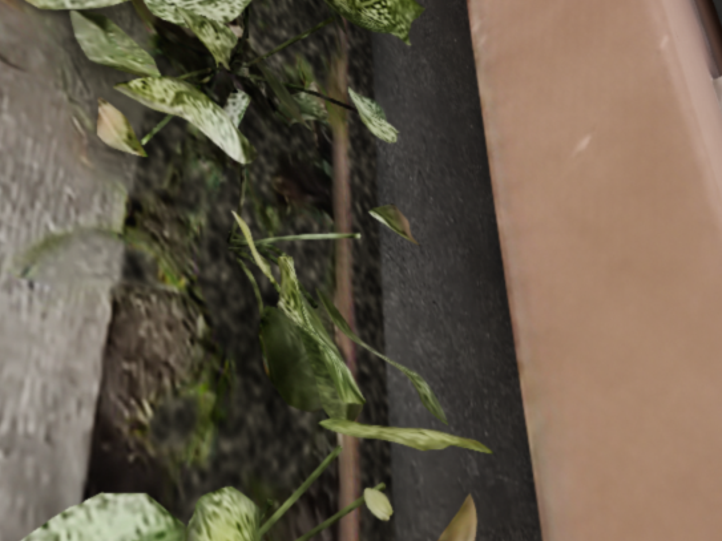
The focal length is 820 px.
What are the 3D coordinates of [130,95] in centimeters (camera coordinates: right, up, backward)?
(-12.6, 9.6, -44.1)

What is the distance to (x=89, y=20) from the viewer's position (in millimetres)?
551

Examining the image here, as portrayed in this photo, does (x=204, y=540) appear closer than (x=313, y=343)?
Yes

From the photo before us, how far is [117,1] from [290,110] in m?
0.152

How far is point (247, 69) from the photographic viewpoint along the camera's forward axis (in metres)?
0.679

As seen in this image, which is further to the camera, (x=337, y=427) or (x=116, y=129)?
(x=116, y=129)

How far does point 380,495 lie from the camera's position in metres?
0.397

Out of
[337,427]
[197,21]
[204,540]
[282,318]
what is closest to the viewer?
[204,540]

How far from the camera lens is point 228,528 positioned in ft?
1.200

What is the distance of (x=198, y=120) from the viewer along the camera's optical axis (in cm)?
49.2

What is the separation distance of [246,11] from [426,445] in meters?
0.387

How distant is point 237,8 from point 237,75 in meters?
0.090

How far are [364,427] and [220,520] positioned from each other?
95mm

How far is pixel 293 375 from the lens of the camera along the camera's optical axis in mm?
558

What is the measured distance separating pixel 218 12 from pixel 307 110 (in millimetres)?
151

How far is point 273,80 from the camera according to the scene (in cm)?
66.8

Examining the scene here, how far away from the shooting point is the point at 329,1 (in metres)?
0.603

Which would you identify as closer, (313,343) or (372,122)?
(313,343)

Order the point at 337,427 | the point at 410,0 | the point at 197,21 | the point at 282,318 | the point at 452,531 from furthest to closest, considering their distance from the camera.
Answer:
the point at 282,318, the point at 197,21, the point at 410,0, the point at 452,531, the point at 337,427

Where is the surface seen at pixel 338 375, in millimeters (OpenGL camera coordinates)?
(-12, -54, -424)

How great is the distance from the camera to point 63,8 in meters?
0.548

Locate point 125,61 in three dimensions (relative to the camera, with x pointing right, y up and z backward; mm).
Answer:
(-159, 141, -546)

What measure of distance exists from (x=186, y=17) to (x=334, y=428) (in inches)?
11.82
